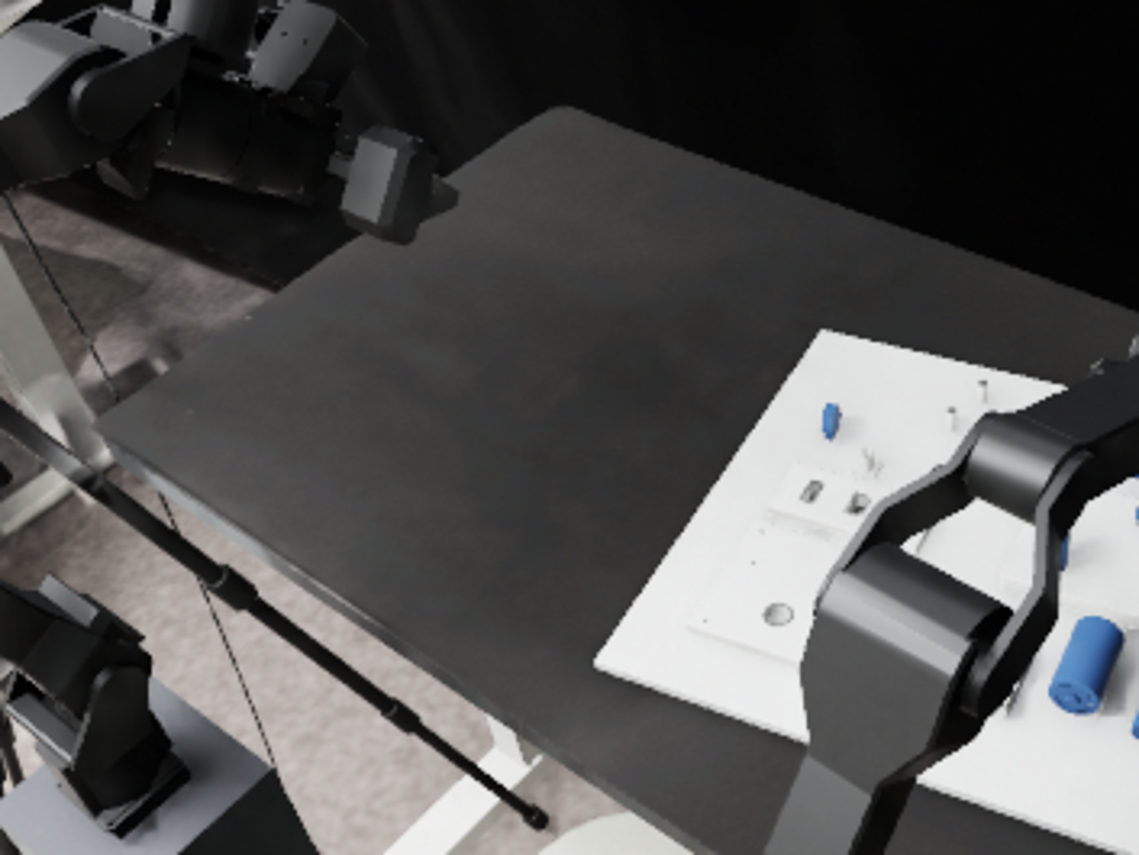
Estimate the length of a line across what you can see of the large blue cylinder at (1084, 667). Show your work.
True span ≈ 6.4 cm
Edge pixels: (1067, 712), (1104, 619)
Span in pixels = √((1104 − 1067)² + (712 − 619)²) = 100 px
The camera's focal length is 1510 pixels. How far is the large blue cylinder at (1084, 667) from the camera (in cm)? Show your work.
Distance = focal length × true span ÷ span in pixels = 1510 × 6.4 ÷ 100 = 96.6 cm
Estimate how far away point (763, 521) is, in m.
1.11
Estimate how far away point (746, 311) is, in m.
1.30
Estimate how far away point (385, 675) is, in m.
2.08
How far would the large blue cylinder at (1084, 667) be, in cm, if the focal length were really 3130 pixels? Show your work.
Distance = focal length × true span ÷ span in pixels = 3130 × 6.4 ÷ 100 = 200.3 cm
